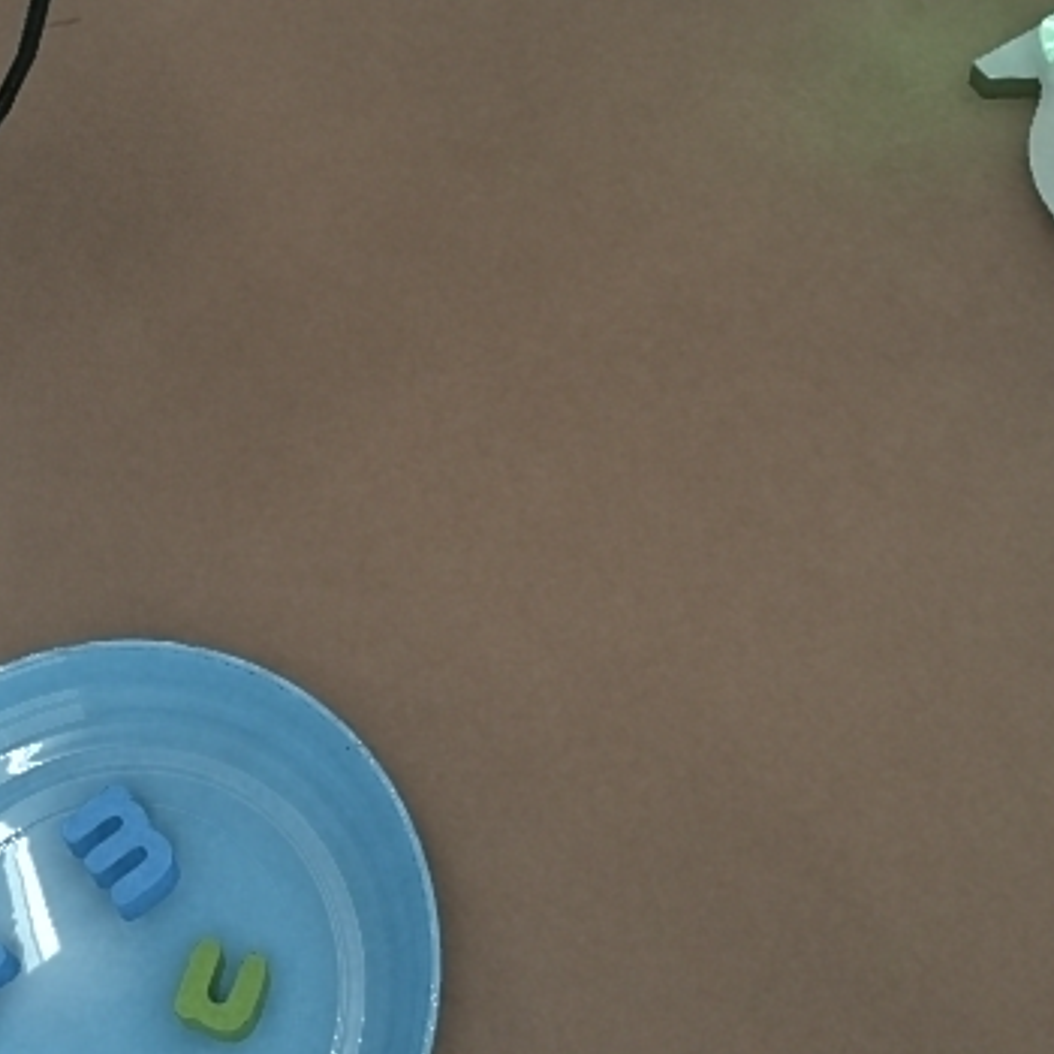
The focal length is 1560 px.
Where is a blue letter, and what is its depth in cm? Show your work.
Location: (112, 835)
Edge pixels: (86, 804), (160, 900)
Size in the image = √((160 − 86)² + (900 − 804)²) = 121 px
Actual size ≈ 3.7 cm
Depth = focal length × actual size ÷ size in the image = 1560 × 3.7 ÷ 121 = 47.7 cm
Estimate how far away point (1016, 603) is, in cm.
48.2
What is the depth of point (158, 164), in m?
0.666
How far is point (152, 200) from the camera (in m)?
0.653
